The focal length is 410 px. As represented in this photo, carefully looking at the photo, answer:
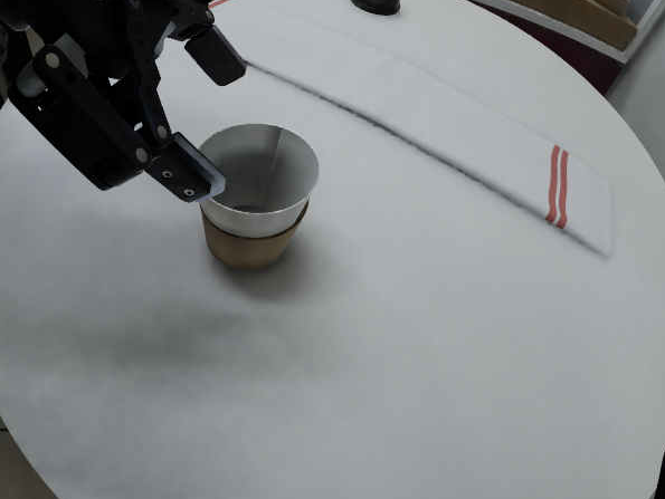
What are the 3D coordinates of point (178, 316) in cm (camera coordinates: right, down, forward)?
(-10.8, 4.8, 27.4)

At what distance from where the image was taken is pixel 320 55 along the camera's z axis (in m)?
0.45

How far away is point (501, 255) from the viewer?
1.168ft

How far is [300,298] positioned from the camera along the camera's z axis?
0.30 meters

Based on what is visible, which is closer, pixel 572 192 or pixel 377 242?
pixel 377 242

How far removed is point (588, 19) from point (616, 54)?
0.441 ft

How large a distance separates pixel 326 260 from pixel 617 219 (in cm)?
36.9

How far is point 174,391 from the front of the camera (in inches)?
9.77

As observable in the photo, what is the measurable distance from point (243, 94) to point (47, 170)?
0.21 meters

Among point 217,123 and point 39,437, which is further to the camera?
point 217,123

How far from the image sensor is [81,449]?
0.699 ft

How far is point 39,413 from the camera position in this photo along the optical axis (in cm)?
21.6

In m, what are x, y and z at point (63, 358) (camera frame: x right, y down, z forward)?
(-0.187, 0.078, 0.239)

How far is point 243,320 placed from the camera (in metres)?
0.28

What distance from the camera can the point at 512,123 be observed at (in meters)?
0.46

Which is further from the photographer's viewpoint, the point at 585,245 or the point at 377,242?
the point at 585,245

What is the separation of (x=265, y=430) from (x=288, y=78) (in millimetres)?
346
